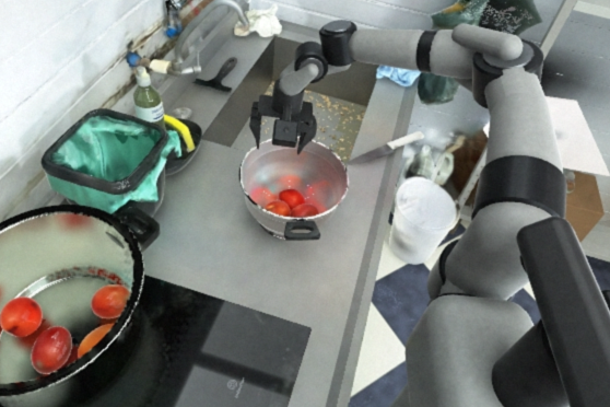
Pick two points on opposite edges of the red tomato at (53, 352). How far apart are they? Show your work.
True size ≈ 6.1 cm
Edges: (38, 336), (64, 363)
Apparent size = sqrt((64 - 38)^2 + (363 - 336)^2) = 37 px
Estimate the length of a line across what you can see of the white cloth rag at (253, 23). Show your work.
True size ≈ 16.8 cm
Edges: (232, 28), (277, 19)
Apparent size = sqrt((277 - 232)^2 + (28 - 19)^2) = 46 px
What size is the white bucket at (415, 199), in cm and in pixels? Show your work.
True size ≈ 38.5 cm
Edges: (391, 250), (443, 186)
Apparent size = sqrt((443 - 391)^2 + (250 - 186)^2) = 82 px
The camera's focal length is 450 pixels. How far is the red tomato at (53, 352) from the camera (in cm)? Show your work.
Depth = focal length * true size / apparent size = 450 * 6.1 / 37 = 74.2 cm
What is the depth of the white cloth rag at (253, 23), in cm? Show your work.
Depth = focal length * true size / apparent size = 450 * 16.8 / 46 = 164.3 cm
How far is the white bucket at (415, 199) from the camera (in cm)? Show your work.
Depth = focal length * true size / apparent size = 450 * 38.5 / 82 = 211.3 cm
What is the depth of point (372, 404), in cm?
164.5
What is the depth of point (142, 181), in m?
0.86
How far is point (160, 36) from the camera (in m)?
1.37
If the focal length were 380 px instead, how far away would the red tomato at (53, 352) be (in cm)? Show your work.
Depth = focal length * true size / apparent size = 380 * 6.1 / 37 = 62.6 cm
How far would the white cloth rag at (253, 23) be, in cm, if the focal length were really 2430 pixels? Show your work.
Depth = focal length * true size / apparent size = 2430 * 16.8 / 46 = 887.5 cm
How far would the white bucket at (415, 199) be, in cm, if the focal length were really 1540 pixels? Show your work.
Depth = focal length * true size / apparent size = 1540 * 38.5 / 82 = 723.0 cm
